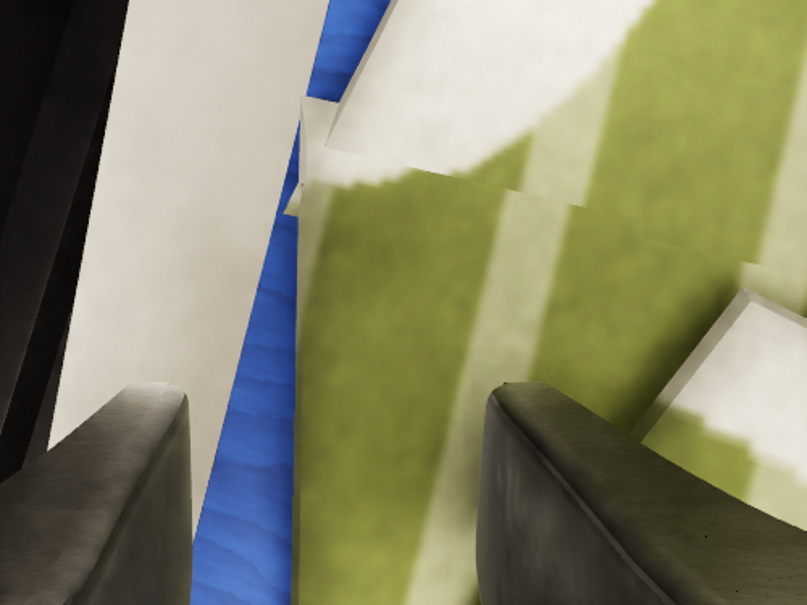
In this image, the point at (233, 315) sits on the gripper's left.
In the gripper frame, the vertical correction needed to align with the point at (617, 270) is 1.6 centimeters up.
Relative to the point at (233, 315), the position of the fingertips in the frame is lower.
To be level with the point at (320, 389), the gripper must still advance 1.4 centimeters.
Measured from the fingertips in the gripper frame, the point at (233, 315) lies 1.5 centimeters left, 2.2 centimeters down and 9.8 centimeters forward.
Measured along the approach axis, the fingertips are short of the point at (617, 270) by 1.4 centimeters.
